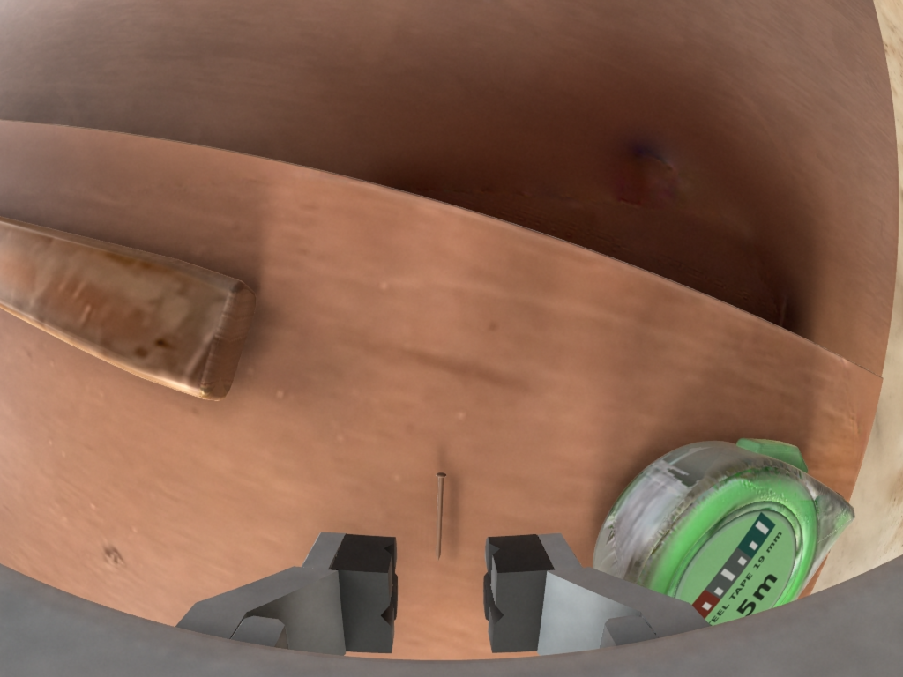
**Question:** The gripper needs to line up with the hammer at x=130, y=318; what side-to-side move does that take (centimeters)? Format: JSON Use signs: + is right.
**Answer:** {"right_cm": -7.2}

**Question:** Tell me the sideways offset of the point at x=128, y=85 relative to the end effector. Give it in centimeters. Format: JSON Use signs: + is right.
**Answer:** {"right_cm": -13.7}

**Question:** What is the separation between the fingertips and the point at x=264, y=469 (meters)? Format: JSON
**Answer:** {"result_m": 0.055}

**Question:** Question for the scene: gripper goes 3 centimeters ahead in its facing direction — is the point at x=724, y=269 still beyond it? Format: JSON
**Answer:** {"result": true}

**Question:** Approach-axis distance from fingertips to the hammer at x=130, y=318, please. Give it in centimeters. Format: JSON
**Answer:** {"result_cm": 0.7}

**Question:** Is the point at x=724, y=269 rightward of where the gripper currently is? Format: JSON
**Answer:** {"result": true}

